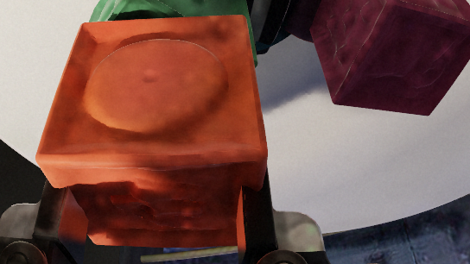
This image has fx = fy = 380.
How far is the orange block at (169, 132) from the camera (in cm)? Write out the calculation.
Real span ≈ 5.3 cm
Edge pixels: (40, 139), (265, 128)
Apparent span = √((265 - 40)² + (139 - 128)²) = 225 px
Depth = focal length × real span / apparent span = 380 × 5.3 / 225 = 9.0 cm
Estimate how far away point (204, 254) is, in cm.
105.4
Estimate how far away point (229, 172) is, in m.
0.090
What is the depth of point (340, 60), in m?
0.152
